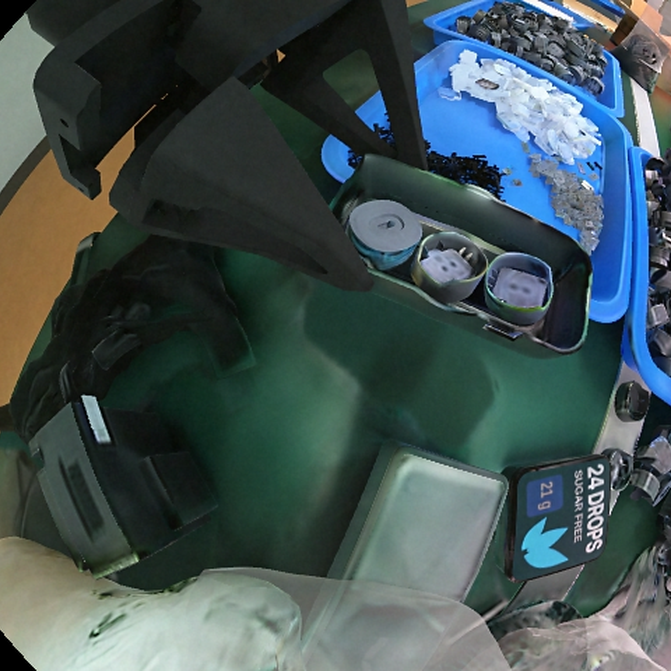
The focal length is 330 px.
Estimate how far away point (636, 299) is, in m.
0.158
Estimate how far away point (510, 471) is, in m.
0.150
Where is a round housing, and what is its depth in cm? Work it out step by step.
Location: (456, 271)
Edge pixels: (419, 247), (476, 285)
Span in pixels = sqrt((476 - 419)^2 + (285 - 247)^2) = 69 px
Real span: about 2.5 cm
Depth = focal length * real span / span in pixels = 330 * 2.5 / 69 = 12.0 cm
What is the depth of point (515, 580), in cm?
12.3
